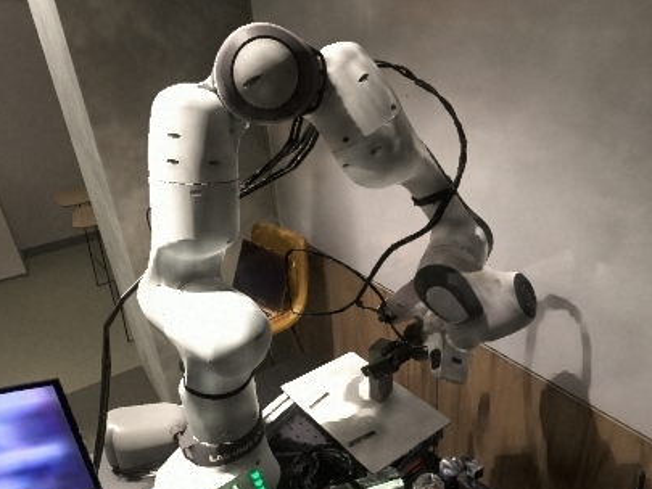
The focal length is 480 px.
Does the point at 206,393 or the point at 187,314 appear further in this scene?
the point at 206,393

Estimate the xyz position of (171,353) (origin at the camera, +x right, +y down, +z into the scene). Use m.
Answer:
(-0.635, 0.450, 1.952)

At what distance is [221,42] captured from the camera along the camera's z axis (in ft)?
5.603

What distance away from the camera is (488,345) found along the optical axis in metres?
1.177

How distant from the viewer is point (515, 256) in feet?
3.392

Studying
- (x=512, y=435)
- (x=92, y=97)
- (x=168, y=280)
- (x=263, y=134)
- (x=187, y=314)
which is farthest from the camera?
(x=263, y=134)

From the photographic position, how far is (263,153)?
191.8cm

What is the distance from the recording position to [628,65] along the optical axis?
0.754m

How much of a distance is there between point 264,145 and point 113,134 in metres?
0.553

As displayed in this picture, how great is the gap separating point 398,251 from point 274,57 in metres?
0.945

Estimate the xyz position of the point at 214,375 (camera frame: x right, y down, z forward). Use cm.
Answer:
(-14.0, 16.7, 59.8)

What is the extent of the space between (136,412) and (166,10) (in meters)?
1.277

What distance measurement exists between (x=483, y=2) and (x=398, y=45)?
0.257 meters

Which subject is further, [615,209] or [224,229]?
[615,209]

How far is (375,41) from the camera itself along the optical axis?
4.004ft

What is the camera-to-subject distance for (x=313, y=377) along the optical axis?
1.041 metres

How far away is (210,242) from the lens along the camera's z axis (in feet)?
1.958
